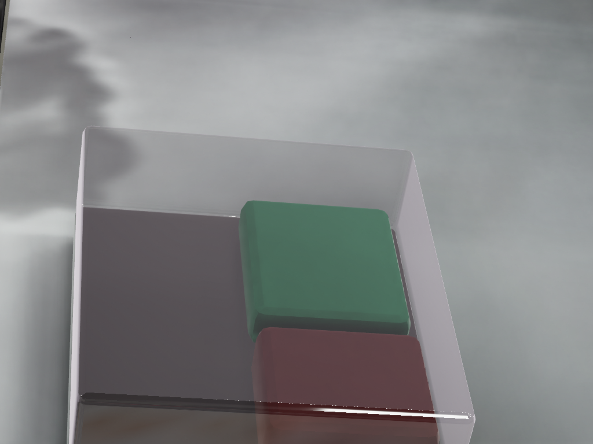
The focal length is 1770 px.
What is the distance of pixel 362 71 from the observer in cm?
61.6

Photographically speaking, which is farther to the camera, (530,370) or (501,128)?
(501,128)

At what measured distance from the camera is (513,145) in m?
0.592

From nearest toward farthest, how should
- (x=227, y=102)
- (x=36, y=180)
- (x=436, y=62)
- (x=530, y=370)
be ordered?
(x=530, y=370) < (x=36, y=180) < (x=227, y=102) < (x=436, y=62)

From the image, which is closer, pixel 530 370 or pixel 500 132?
pixel 530 370

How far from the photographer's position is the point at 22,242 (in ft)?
1.674

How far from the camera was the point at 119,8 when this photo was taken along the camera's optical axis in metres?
0.627

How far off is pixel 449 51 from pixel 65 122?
0.495 feet

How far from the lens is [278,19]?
63.8 cm

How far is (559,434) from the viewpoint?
1.564 feet

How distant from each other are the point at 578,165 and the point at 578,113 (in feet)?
0.109

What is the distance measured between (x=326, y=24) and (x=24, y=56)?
113 mm

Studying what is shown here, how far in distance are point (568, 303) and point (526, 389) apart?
4.5 centimetres

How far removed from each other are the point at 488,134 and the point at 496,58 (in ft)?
0.171

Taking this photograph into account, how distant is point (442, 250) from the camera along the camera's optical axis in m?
0.537

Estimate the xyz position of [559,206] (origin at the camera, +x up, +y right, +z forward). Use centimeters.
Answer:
(0.5, 8.4, 56.6)

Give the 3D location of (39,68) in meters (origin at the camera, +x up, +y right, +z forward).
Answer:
(0.051, -0.085, 0.588)

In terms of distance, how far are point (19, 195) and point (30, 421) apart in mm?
98

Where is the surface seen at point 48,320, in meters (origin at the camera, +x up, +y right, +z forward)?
(-0.027, -0.068, 0.484)

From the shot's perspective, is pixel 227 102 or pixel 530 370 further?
pixel 227 102

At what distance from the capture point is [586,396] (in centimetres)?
49.1

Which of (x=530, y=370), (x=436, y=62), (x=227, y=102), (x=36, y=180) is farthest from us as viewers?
(x=436, y=62)

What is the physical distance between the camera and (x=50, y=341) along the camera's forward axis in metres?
0.477
